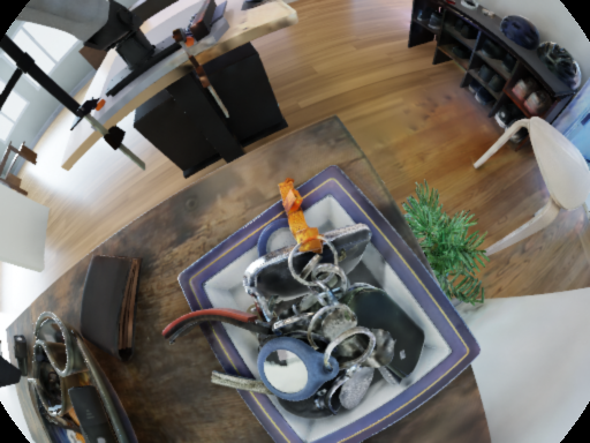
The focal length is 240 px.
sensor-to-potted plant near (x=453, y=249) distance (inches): 18.0
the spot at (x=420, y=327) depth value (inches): 4.8
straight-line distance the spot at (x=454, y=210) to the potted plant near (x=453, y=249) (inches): 20.3
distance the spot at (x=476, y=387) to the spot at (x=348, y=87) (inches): 54.9
